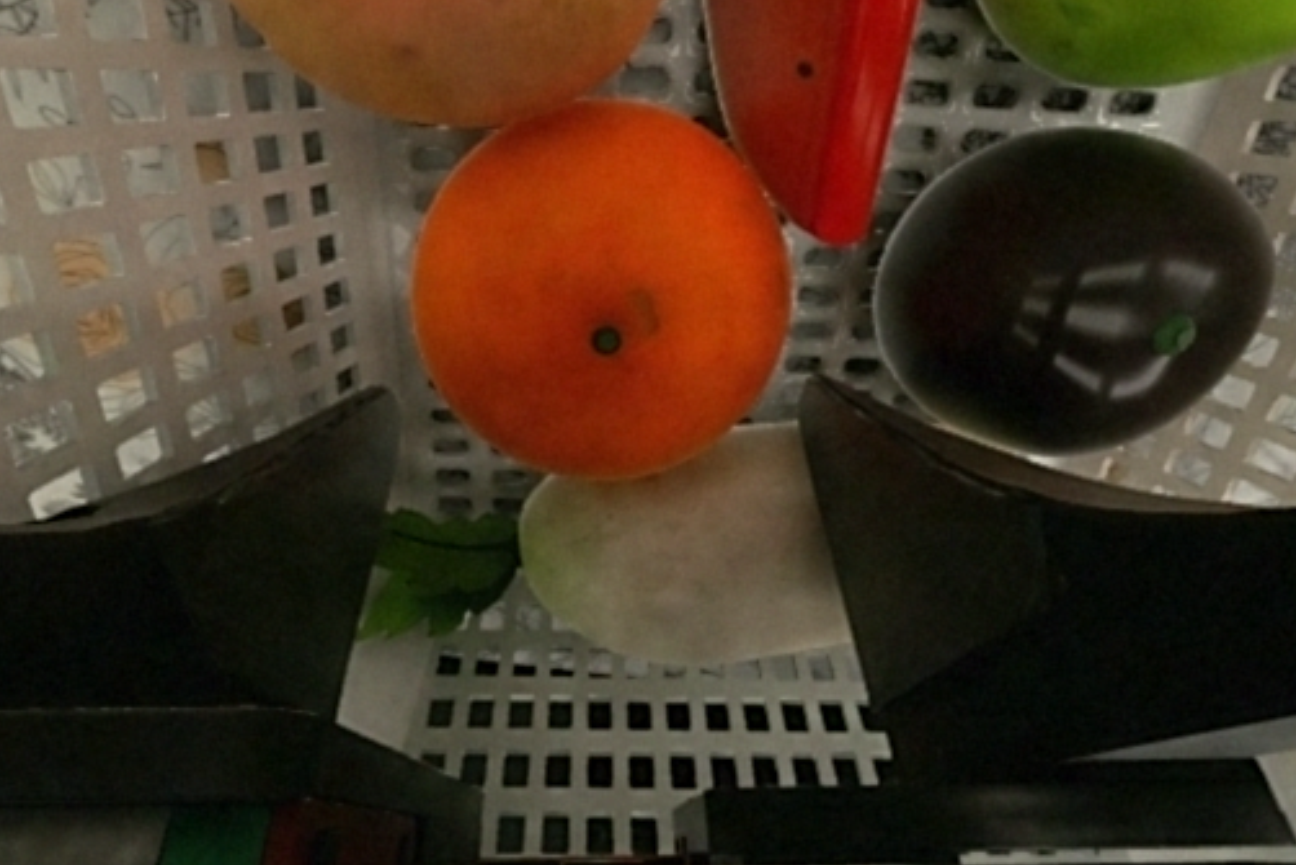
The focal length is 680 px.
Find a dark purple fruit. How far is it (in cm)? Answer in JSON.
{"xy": [1106, 228], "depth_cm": 10.9}
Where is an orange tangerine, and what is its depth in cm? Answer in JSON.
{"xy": [582, 298], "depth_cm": 11.3}
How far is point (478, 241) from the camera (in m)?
0.11
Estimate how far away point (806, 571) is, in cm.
14.4
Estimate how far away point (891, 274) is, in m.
0.14
